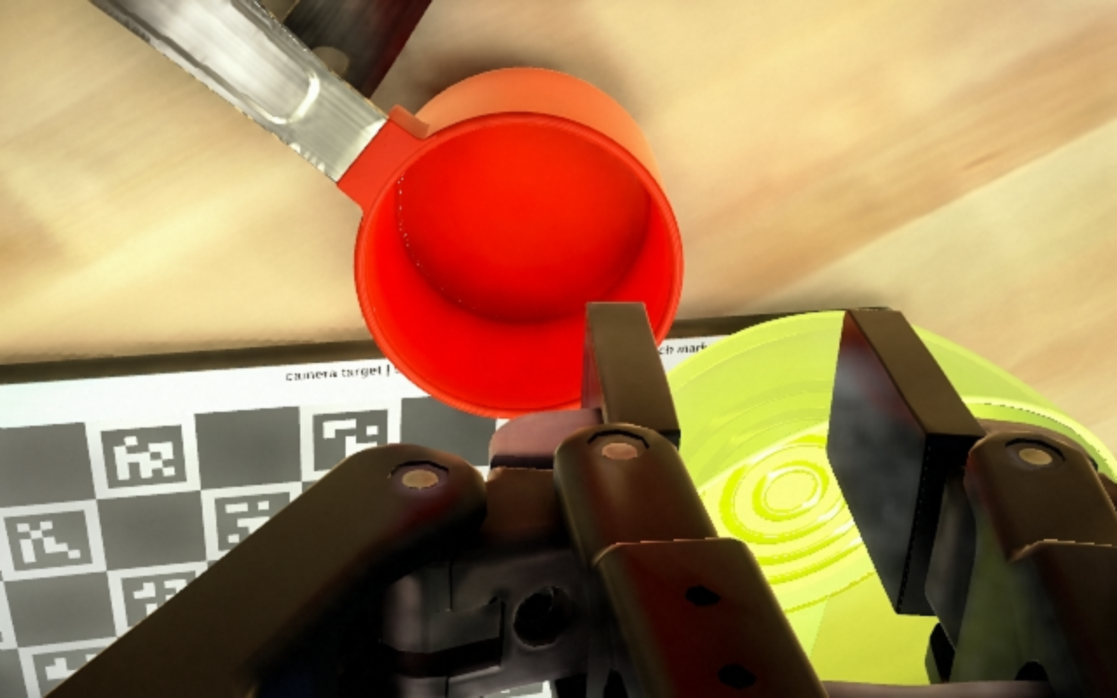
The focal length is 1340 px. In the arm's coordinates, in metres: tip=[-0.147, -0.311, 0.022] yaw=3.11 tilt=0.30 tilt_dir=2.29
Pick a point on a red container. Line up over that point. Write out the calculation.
Red container: at (447, 185)
Going straight down, the gripper lands at: (577, 99)
Gap right in the image ≈ -0.023 m
Gap up in the image ≈ -0.017 m
Image right, in the arm's axes = (cos(yaw), sin(yaw)) = (cos(3.11), sin(3.11)) = (-1.000, 0.032)
Image up, in the arm's axes = (-sin(yaw), cos(yaw)) = (-0.032, -1.000)
Move = gap right × image right + gap up × image up = -0.023 × (-1.000, 0.032) + (-0.017) × (-0.032, -1.000) = (0.024, 0.016) m
New position = tip + move = (-0.147, -0.311) + (0.024, 0.016) = (-0.123, -0.295) m
Length of the move = √(0.024² + 0.016²) = 0.029 m
Lined up before moving (within 0.02 m)? 0.029 ≥ 0.02, so no
